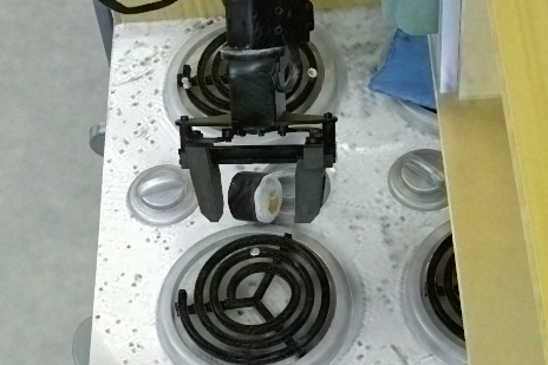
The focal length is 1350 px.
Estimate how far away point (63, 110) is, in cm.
187.6
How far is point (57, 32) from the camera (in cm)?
196.9
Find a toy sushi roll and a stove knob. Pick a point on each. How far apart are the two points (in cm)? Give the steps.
Toy sushi roll: at (258, 197), depth ≈ 93.7 cm
Stove knob: at (158, 191), depth ≈ 98.3 cm
Offset across the image ≈ 7.0 cm
Depth offset = 98.3 − 93.7 = 4.6 cm
Total distance = √(offset across the image² + depth offset²) = √(7.0² + 4.6²) = 8.4 cm
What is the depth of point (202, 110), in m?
1.018
